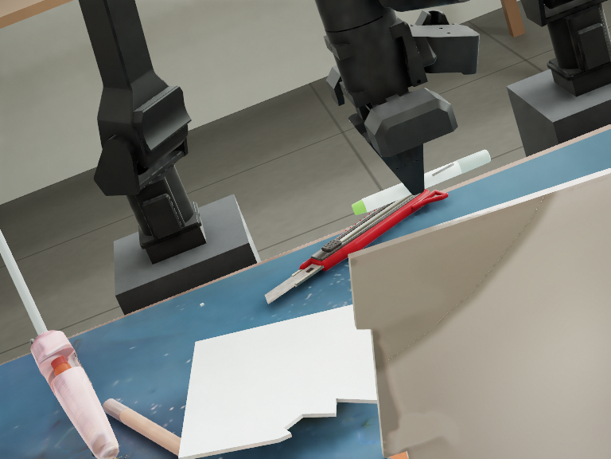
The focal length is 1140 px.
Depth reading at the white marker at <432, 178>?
Around 949 mm.
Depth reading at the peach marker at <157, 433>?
Around 828 mm.
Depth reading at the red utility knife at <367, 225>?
Around 1015 mm.
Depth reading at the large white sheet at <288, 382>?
Around 794 mm.
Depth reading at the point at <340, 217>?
Around 2917 mm.
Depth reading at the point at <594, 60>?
Around 1131 mm.
